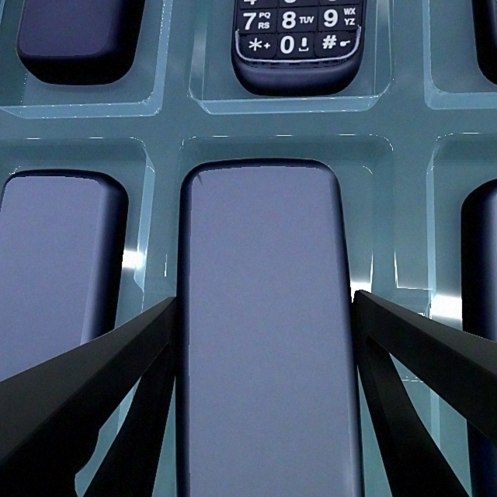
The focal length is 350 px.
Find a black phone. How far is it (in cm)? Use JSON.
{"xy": [295, 321], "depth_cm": 9.9}
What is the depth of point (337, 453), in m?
0.093
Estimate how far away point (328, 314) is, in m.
0.100
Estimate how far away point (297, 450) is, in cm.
9.3
